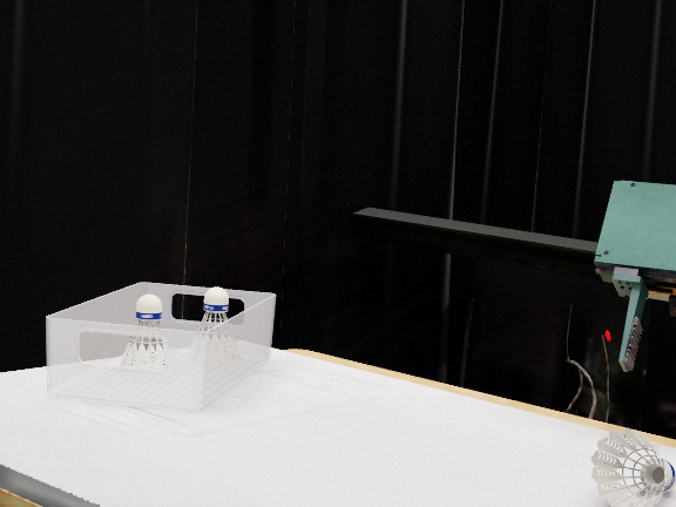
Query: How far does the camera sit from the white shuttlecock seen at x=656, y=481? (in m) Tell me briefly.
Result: Looks like 1.03 m.
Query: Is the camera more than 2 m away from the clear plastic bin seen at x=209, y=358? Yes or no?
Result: no
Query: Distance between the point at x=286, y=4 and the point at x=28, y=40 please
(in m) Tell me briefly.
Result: About 0.57 m, straight-line.
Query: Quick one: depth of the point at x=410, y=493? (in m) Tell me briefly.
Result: Roughly 0.99 m.
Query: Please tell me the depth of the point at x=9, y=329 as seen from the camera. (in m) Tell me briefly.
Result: Estimated at 2.35 m.
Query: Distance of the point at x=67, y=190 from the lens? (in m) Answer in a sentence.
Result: The point at x=67, y=190 sits about 2.39 m away.
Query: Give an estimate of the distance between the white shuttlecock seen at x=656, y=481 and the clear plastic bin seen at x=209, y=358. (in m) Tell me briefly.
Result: About 0.42 m.
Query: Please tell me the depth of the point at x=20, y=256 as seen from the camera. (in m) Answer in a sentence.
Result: I'd estimate 2.36 m.
